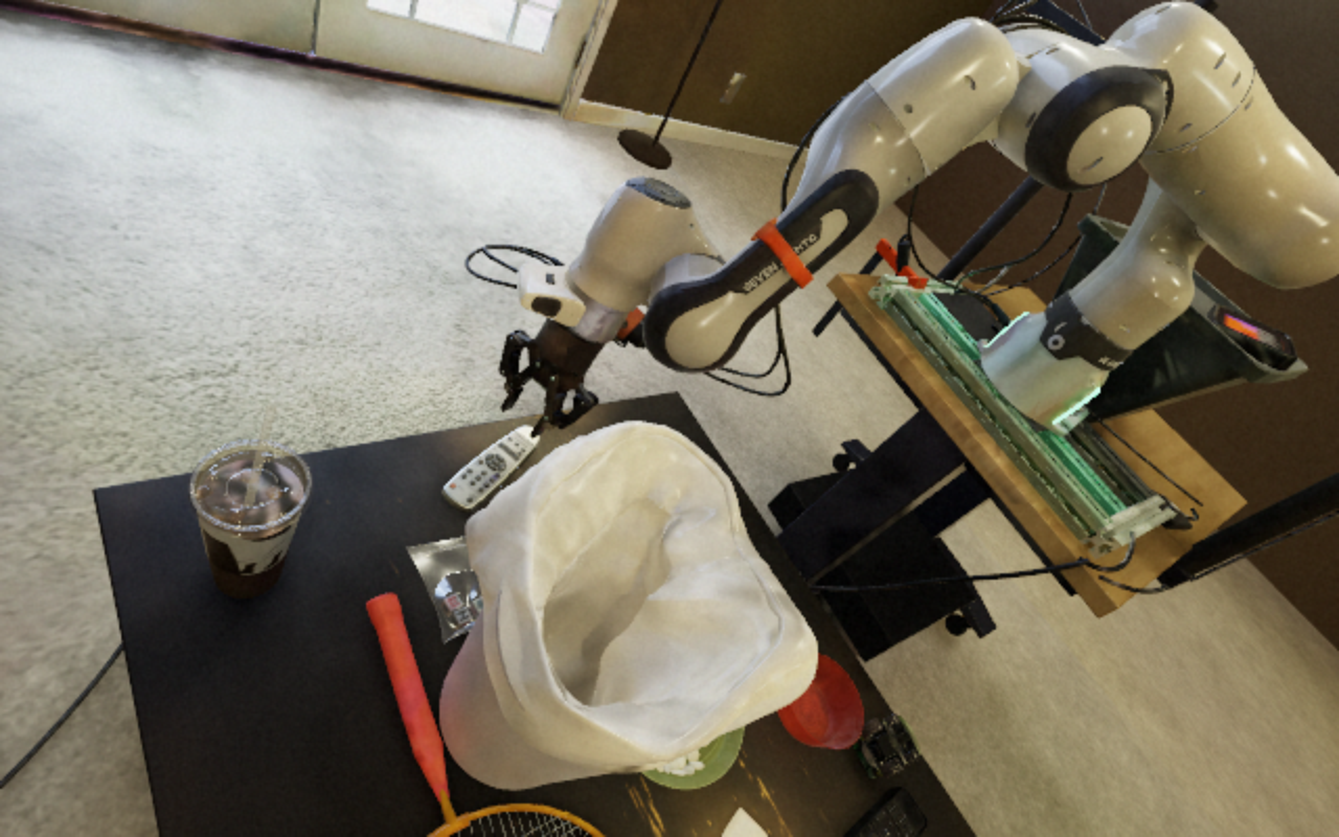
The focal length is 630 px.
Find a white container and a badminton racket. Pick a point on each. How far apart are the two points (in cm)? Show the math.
White container: pixel (607, 591), depth ≈ 62.0 cm
Badminton racket: pixel (429, 735), depth ≈ 60.5 cm
Offset in the image plane ≈ 21.6 cm
Depth offset = 62.0 − 60.5 = 1.5 cm
Distance = √(offset in the image plane² + depth offset²) = √(21.6² + 1.5²) = 21.7 cm
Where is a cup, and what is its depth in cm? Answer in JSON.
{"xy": [245, 566], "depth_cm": 57.0}
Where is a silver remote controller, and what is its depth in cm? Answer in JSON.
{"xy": [503, 459], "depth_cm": 84.4}
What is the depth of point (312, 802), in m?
0.553
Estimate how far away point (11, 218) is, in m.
1.182
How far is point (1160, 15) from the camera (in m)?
0.571
